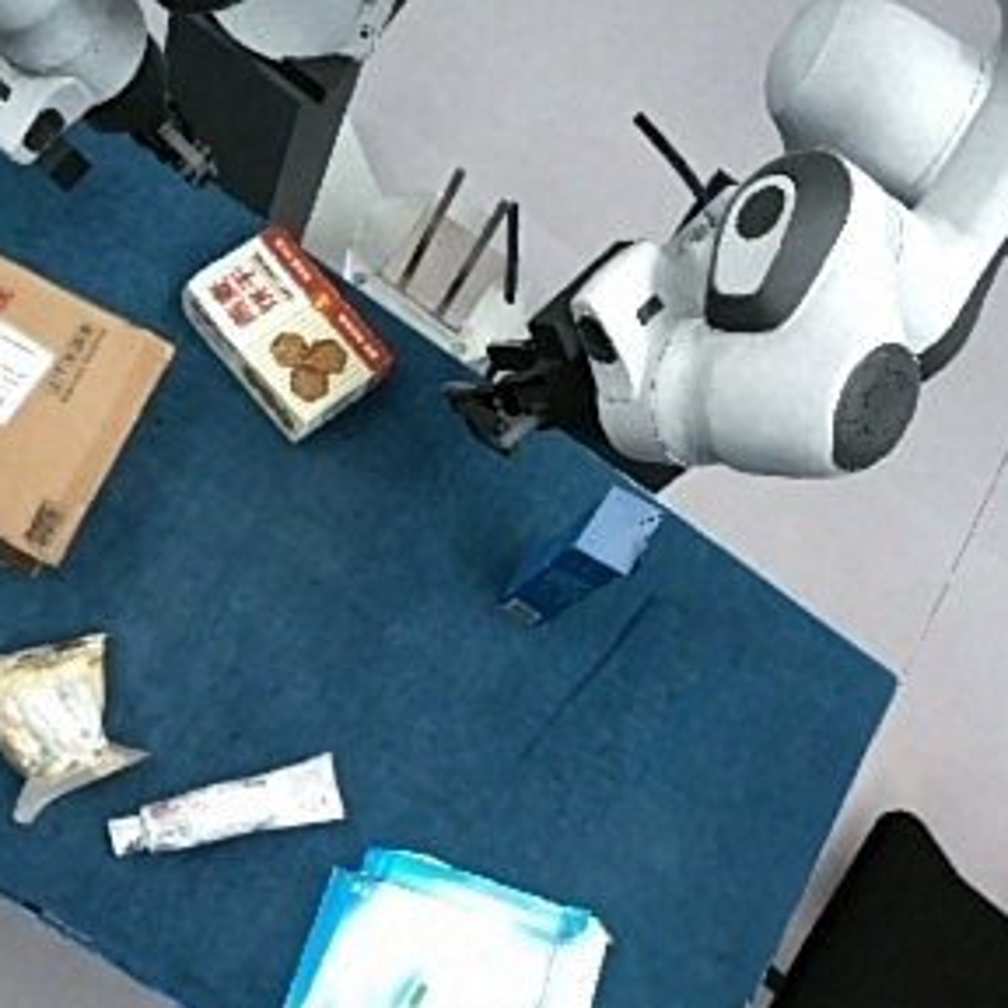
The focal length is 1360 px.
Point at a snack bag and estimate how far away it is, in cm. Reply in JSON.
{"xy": [57, 684], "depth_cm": 102.8}
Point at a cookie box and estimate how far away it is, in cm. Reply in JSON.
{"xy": [250, 327], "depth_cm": 111.9}
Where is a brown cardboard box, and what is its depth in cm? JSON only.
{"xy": [57, 390], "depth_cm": 103.4}
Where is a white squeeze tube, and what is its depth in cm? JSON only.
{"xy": [271, 792], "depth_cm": 108.4}
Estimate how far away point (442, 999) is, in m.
1.108
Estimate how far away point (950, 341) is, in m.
0.812
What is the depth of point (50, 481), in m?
1.020
